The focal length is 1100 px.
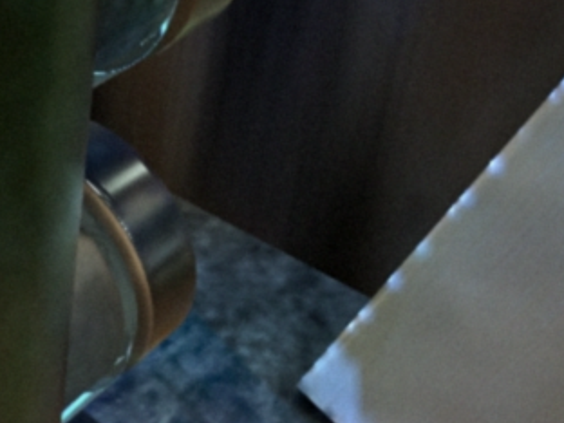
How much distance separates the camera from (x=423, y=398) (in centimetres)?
40.6

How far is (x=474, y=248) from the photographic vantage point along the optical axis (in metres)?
0.375

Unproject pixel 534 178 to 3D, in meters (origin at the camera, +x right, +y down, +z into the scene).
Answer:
(0.080, -0.010, 0.354)

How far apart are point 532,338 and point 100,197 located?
23.8cm

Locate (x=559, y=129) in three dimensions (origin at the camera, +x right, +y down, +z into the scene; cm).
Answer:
(8.6, -2.5, 34.4)

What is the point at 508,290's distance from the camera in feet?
1.217

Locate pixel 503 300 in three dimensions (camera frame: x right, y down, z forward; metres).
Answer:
(0.075, 0.030, 0.373)

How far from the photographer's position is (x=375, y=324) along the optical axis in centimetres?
41.1

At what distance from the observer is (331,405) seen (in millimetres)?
437

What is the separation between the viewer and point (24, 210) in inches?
4.53

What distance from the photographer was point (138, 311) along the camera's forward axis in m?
0.171

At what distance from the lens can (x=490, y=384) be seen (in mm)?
386

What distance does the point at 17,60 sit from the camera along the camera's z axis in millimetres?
106
